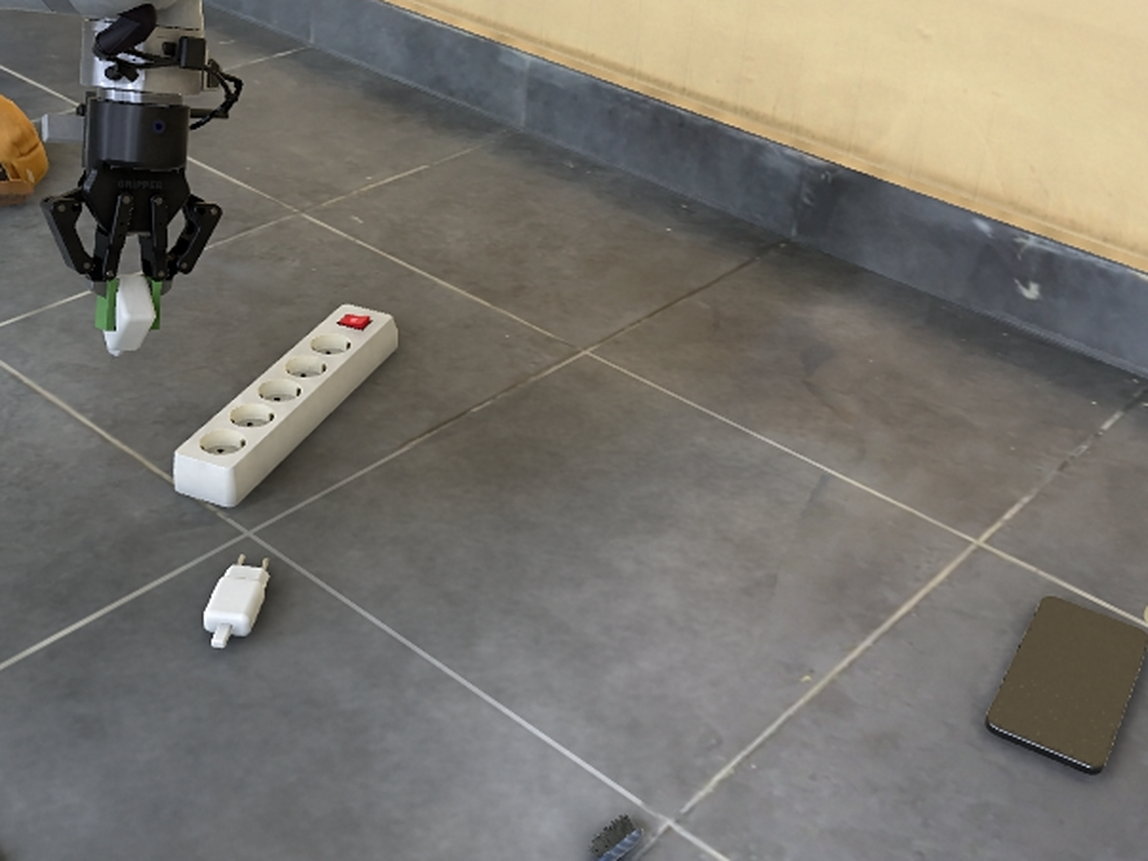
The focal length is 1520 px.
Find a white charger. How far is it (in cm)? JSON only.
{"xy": [128, 303], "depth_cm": 114.7}
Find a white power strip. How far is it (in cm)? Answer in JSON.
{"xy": [271, 431], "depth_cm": 121.7}
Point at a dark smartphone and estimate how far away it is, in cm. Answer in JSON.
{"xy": [1082, 677], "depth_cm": 105.0}
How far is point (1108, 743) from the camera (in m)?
0.994
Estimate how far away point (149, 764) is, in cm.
94.7
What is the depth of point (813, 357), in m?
1.436
